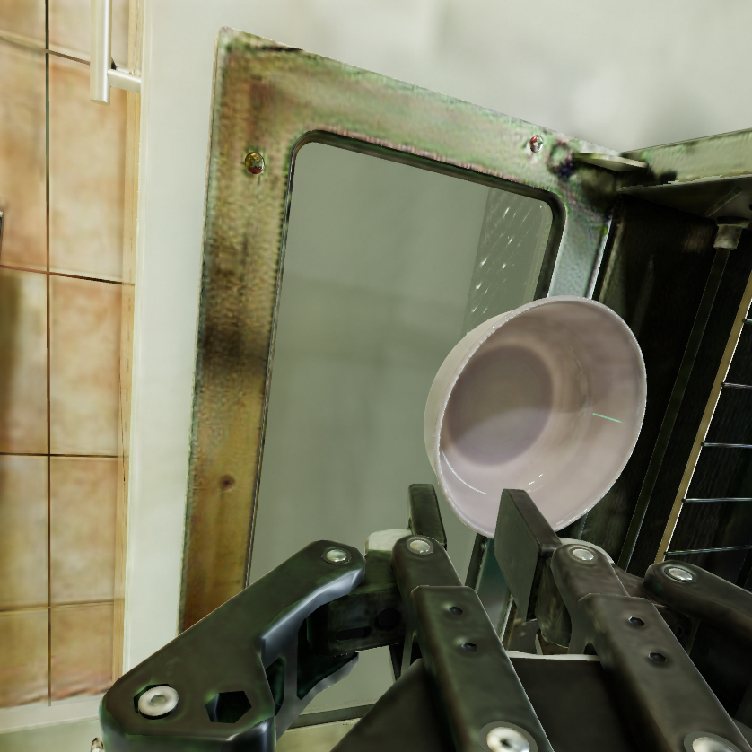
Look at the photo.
Q1. Relative to the TCP, is point (476,366) off to the right?
A1. yes

Q2. How far left/right, up/down and in/out from the fingertips is the pink bowl at (574,392) (m)? Just the number. Positive means right and down and forward.
A2. +0.082, -0.006, +0.139

Q3. How far forward must the end effector still travel before its fingertips come level with point (601,206) (m)? Just the number.
A3. 0.148

Q4. In the wrist view, how should the gripper be shifted to sit in line with point (601,206) (m)? Just the number. Positive means right and down.
A4. +0.087, -0.097

Q5. In the direction the fingers point, how far is point (476,366) ahead of the jaws (m)? Just the number.
A5. 0.121

